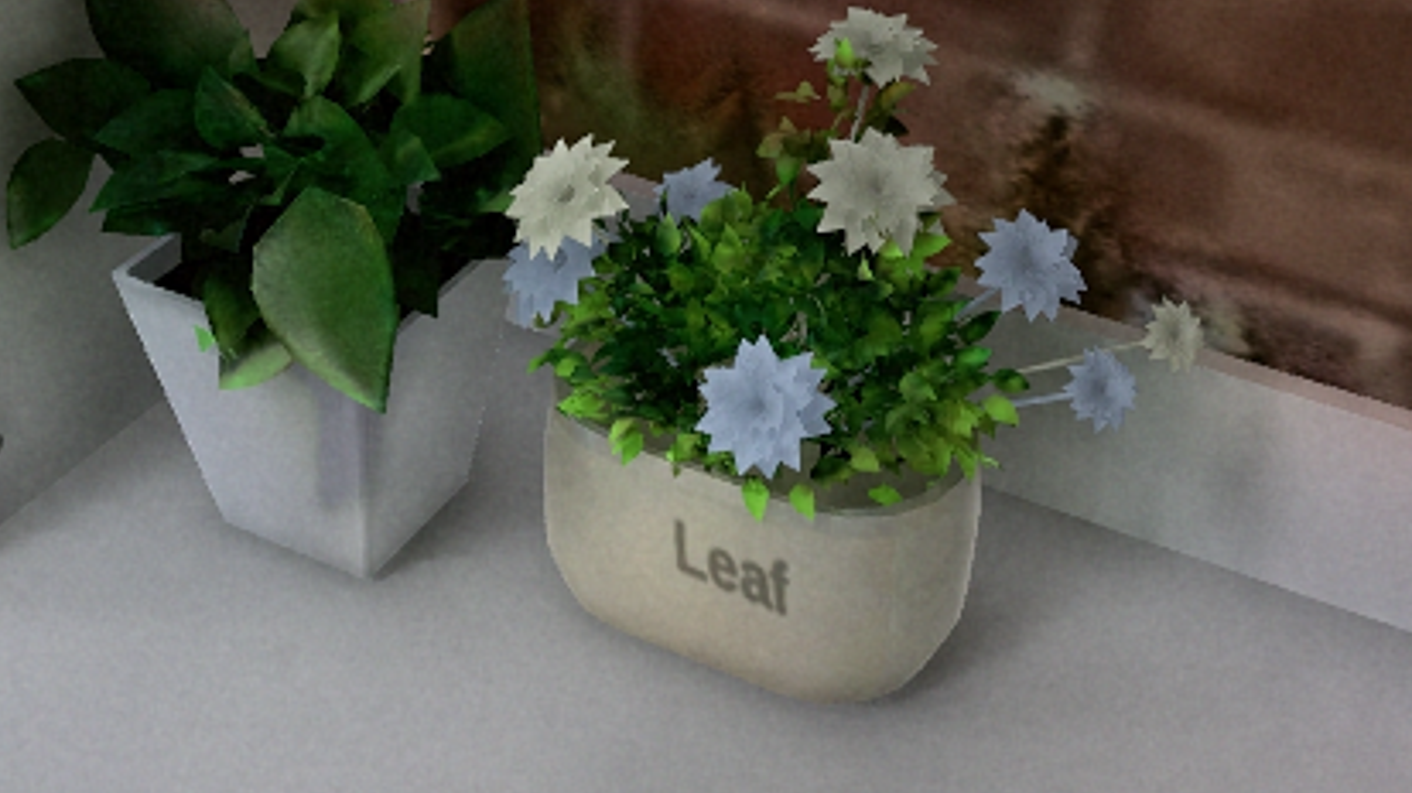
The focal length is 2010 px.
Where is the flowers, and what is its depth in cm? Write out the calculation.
Pixel: (849, 528)
Endpoints: (581, 140), (974, 548)
Size in the image = √((974 - 581)² + (548 - 140)²) = 566 px
Actual size ≈ 17.0 cm
Depth = focal length · actual size / size in the image = 2010 · 17.0 / 566 = 60.4 cm
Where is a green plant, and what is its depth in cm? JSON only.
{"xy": [347, 364], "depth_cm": 54.6}
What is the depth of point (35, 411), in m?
0.693
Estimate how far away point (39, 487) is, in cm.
70.8
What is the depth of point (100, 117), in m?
0.626
